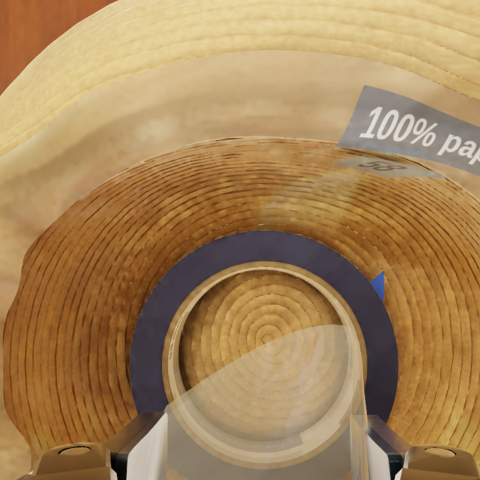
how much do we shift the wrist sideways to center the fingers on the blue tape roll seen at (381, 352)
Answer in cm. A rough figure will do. right: 5 cm
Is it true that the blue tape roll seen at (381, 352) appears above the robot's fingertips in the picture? yes
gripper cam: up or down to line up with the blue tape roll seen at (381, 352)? up
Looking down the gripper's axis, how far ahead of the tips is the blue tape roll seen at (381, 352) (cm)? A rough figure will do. 6 cm
